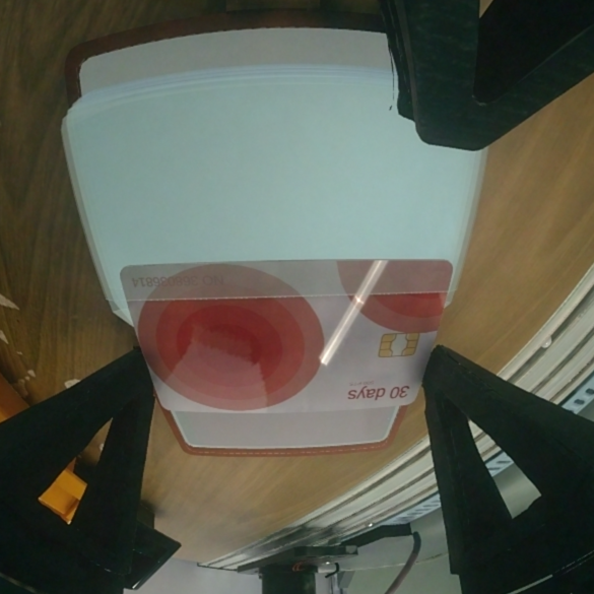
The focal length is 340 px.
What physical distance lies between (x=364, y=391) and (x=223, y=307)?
51 millimetres

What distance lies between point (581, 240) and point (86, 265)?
0.566ft

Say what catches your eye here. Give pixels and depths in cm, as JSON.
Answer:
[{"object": "credit card", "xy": [259, 344], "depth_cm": 9.0}]

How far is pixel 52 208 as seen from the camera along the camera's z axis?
0.258 ft

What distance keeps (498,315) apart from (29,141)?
165 mm

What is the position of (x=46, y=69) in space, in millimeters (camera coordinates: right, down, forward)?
(-64, -58, 55)

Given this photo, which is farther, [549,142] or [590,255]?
[590,255]

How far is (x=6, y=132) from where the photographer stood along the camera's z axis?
2.46 inches

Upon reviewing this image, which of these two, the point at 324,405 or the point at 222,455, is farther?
the point at 222,455

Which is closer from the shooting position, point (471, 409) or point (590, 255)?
point (471, 409)

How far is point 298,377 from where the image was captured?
0.319 feet

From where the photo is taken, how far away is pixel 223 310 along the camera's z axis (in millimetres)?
84

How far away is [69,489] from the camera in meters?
0.13

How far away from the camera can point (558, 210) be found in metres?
0.09

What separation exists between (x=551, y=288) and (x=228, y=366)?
0.12 meters

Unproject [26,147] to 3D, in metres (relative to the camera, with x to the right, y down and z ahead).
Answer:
(-0.076, -0.042, 0.067)

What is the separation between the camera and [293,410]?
10.5 cm

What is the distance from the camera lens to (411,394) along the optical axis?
0.343 feet
